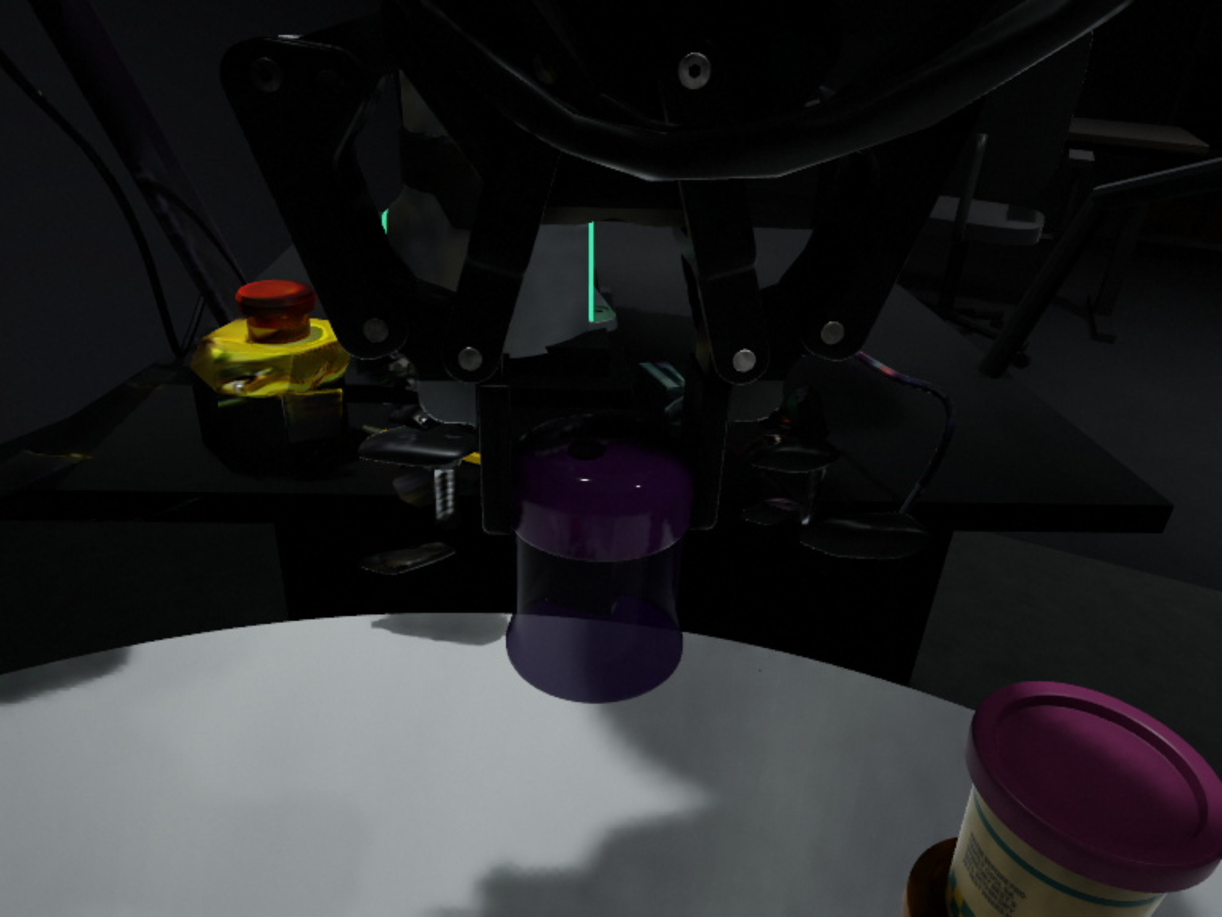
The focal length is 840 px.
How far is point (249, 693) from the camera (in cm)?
41.2
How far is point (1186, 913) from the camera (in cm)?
33.6
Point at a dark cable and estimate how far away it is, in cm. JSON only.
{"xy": [930, 467], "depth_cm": 44.9}
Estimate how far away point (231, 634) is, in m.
0.449
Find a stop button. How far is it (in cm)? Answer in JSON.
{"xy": [256, 365], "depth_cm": 45.6}
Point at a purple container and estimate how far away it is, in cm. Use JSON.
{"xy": [559, 637], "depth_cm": 19.8}
